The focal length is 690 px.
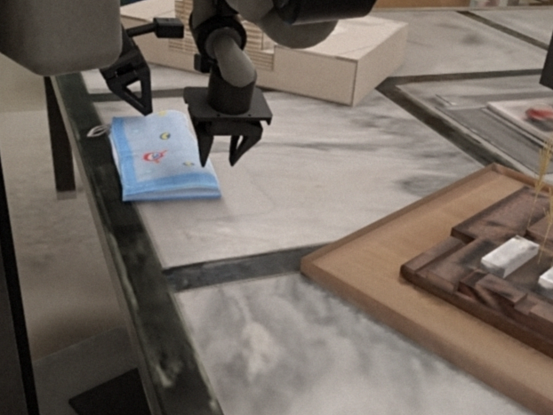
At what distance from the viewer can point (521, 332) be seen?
0.69m

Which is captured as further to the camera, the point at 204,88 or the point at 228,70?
the point at 204,88

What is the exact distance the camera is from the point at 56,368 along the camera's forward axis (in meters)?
1.08

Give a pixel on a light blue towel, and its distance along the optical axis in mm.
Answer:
(167, 143), 1046 mm

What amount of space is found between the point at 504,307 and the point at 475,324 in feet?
0.12

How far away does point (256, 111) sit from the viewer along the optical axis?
875 millimetres

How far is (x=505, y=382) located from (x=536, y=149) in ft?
2.10

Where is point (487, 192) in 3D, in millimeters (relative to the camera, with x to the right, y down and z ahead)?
(304, -22, 991)

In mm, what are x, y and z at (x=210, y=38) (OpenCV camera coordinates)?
(-73, -186, 775)

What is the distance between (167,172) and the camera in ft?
3.13

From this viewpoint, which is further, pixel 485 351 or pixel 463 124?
pixel 463 124

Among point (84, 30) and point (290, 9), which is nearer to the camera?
point (290, 9)

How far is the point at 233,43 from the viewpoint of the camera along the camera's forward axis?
77.8 cm

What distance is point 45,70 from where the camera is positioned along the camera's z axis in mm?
606

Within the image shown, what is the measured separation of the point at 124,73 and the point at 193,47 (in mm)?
368

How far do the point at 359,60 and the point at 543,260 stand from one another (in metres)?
0.61

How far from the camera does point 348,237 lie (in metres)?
0.84

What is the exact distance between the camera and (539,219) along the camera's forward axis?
865 mm
